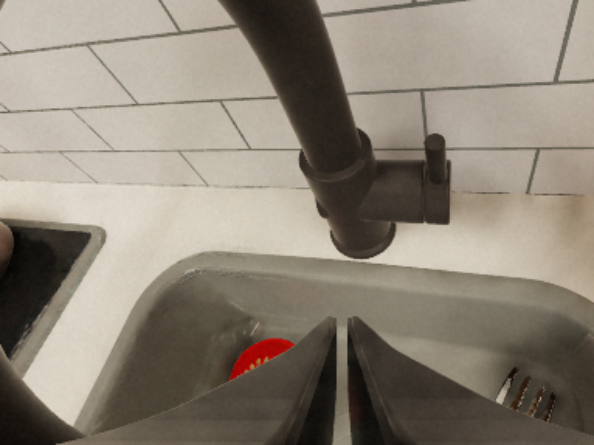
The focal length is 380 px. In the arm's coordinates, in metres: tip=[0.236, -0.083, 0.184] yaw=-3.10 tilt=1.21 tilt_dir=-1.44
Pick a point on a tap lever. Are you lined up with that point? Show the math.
Tap lever: pixel (431, 200)
Going straight down, the gripper lands at: (401, 406)
Gap right in the image ≈ 0.030 m
Gap up in the image ≈ 0.059 m
Image right, in the arm's axes = (cos(yaw), sin(yaw)) = (cos(-3.10), sin(-3.10)) = (-0.999, -0.042)
Image up, in the arm's axes = (-sin(yaw), cos(yaw)) = (0.042, -0.999)
Move = gap right * image right + gap up * image up = 0.030 * (-0.999, -0.042) + 0.059 * (0.042, -0.999) = (-0.027, -0.060) m
New position = tip + move = (0.236, -0.083) + (-0.027, -0.060) = (0.209, -0.143) m
Length of the move = sqrt((-0.027)^2 + (-0.060)^2) = 0.066 m
Lined up (within 0.02 m)? 0.066 >= 0.02, so no
